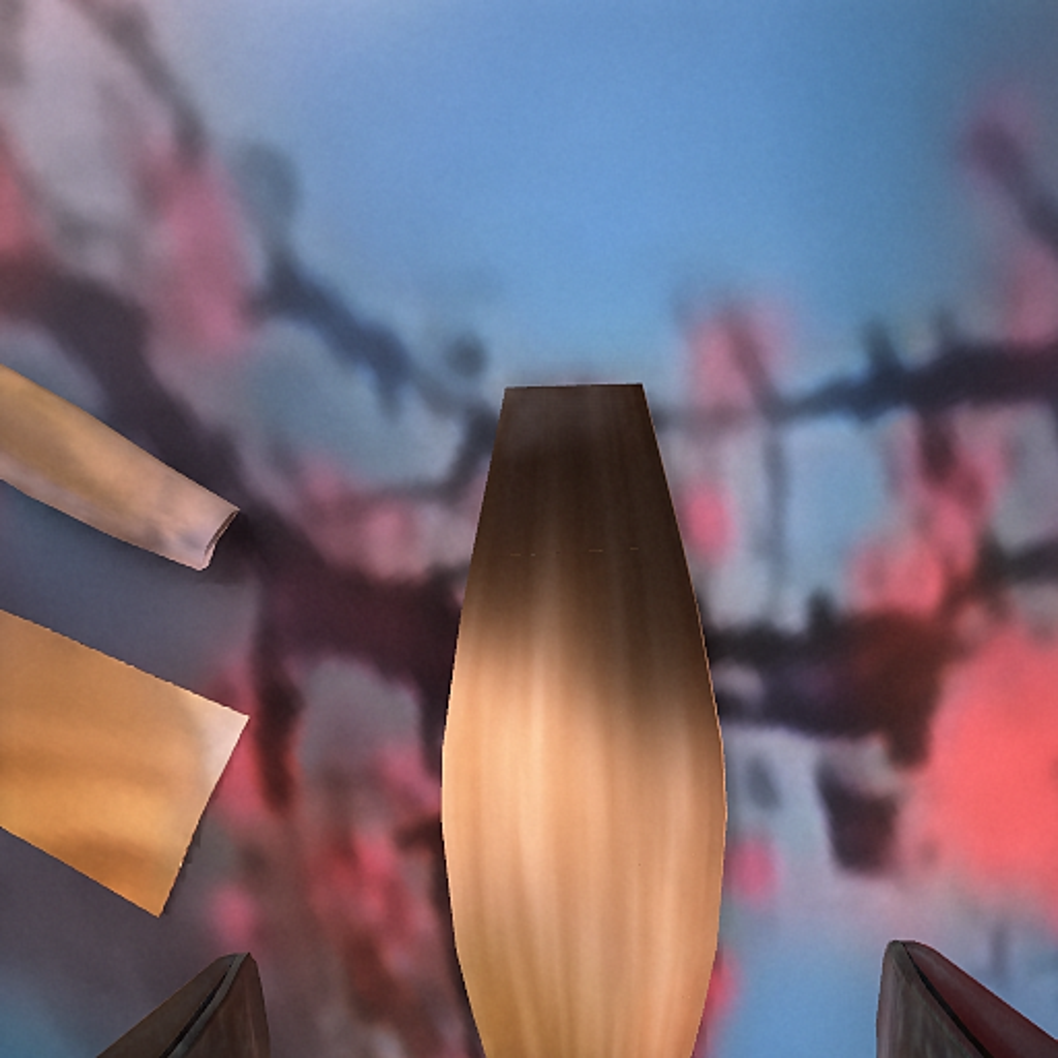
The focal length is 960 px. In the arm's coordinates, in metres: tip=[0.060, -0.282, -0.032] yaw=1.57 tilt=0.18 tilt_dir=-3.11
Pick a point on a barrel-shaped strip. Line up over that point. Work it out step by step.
Barrel-shaped strip: at (565, 773)
Where the gripper would land: (559, 886)
Offset right in the image ≈ 0.001 m
Offset up in the image ≈ 0.014 m
Image right, in the arm's axes = (cos(yaw), sin(yaw)) = (cos(1.57), sin(1.57)) = (0.001, 1.000)
Image up, in the arm's axes = (-sin(yaw), cos(yaw)) = (-1.000, 0.001)
Move = offset right × image right + offset up × image up = 0.001 × (0.001, 1.000) + 0.014 × (-1.000, 0.001) = (-0.014, 0.001) m
Goal = tip + move = (0.060, -0.282) + (-0.014, 0.001) = (0.046, -0.281) m
Length of the move = √((-0.014)² + 0.001²) = 0.014 m
Lined up before moving (within 0.02 m)? 0.014 < 0.02, so yes
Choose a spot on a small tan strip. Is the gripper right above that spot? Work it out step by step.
Small tan strip: at (104, 490)
Where the gripper would land: (559, 886)
Offset right in the image ≈ -0.048 m
Offset up in the image ≈ 0.048 m
Image right, in the arm's axes = (cos(yaw), sin(yaw)) = (cos(1.57), sin(1.57)) = (0.001, 1.000)
Image up, in the arm's axes = (-sin(yaw), cos(yaw)) = (-1.000, 0.001)
Move = offset right × image right + offset up × image up = -0.048 × (0.001, 1.000) + 0.048 × (-1.000, 0.001) = (-0.048, -0.048) m
Goal = tip + move = (0.060, -0.282) + (-0.048, -0.048) = (0.012, -0.330) m
Length of the move = √((-0.048)² + (-0.048)²) = 0.068 m
Lined up (within 0.02 m)? 0.068 ≥ 0.02, so no
